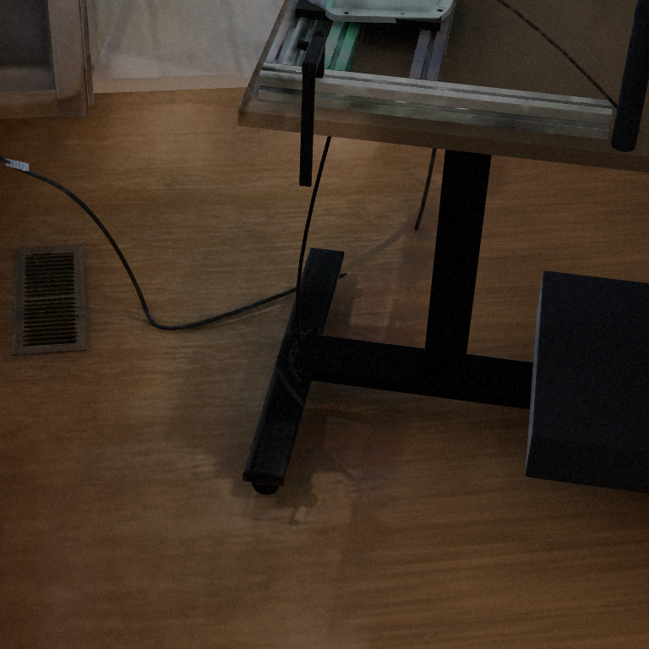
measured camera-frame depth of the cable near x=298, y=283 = 2.2 m
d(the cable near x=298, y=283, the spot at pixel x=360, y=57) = 0.4 m
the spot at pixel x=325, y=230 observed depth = 2.9 m
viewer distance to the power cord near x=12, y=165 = 2.4 m
